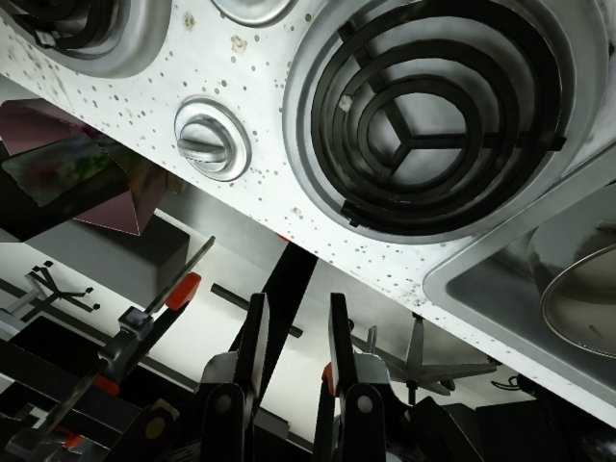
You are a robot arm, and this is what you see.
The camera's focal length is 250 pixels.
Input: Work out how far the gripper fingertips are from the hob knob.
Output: Around 10.9 cm
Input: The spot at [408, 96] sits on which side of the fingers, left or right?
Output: Right
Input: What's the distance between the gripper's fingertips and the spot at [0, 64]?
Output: Around 27.7 cm
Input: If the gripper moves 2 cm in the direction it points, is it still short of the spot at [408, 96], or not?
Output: Yes
